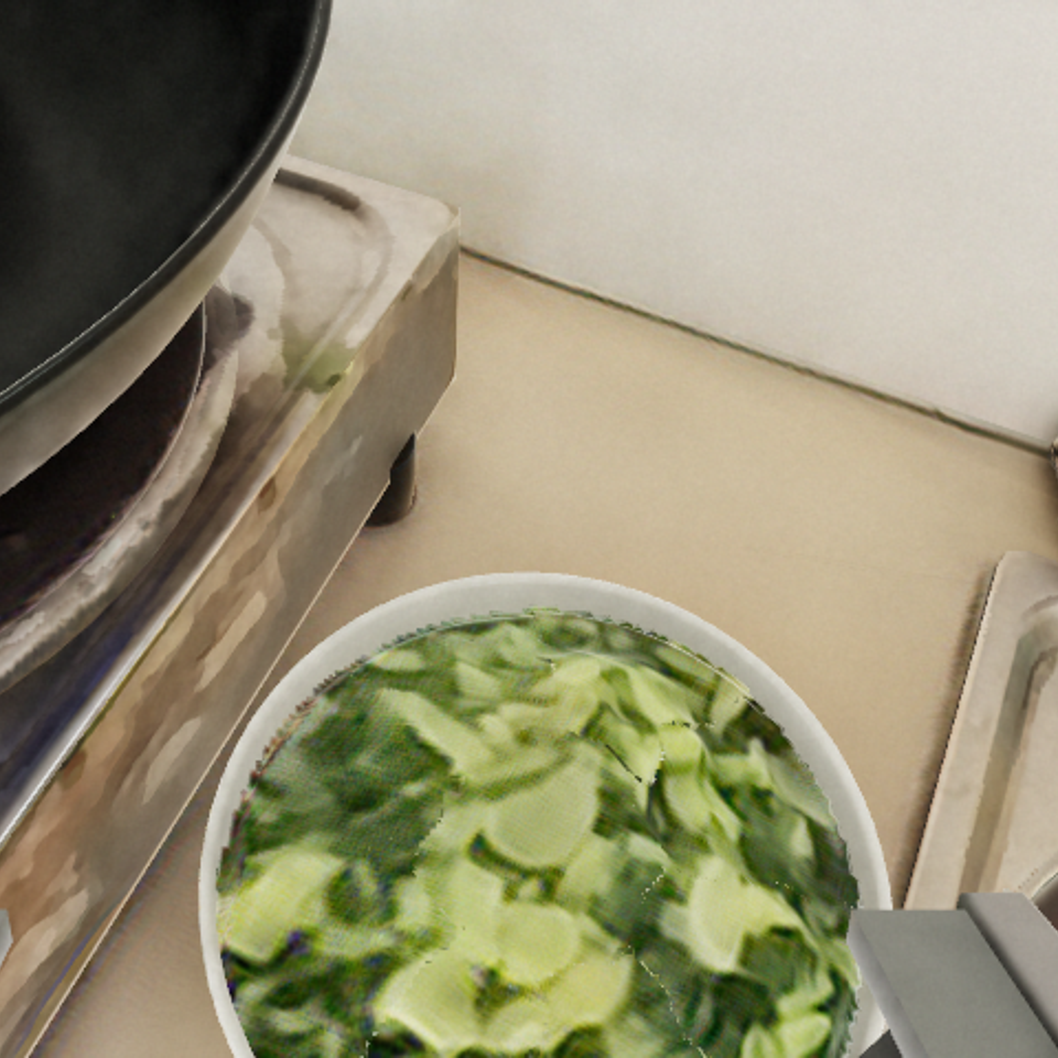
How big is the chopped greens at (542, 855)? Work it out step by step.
Actual size ~ 4.9 cm
Endpoints: (500, 951), (595, 740)
Apparent size = sqrt((595 - 500)**2 + (951 - 740)**2) = 231 px
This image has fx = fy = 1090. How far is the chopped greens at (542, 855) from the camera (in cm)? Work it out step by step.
Depth = focal length * actual size / apparent size = 1090 * 4.9 / 231 = 23.1 cm
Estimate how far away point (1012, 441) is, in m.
0.420
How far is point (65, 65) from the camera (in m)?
0.312
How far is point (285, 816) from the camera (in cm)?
25.1
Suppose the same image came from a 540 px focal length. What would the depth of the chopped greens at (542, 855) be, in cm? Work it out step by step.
Depth = focal length * actual size / apparent size = 540 * 4.9 / 231 = 11.5 cm
